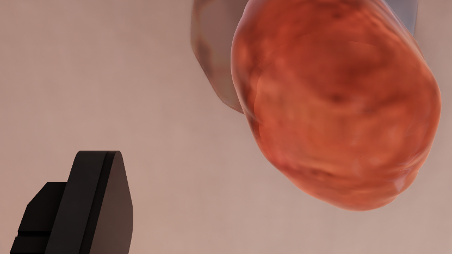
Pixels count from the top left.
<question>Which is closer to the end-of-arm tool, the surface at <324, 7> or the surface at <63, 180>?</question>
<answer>The surface at <324, 7>.</answer>
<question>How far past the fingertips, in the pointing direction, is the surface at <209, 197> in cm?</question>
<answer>10.6 centimeters.</answer>
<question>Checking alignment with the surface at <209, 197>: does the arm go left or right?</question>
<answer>Left.</answer>
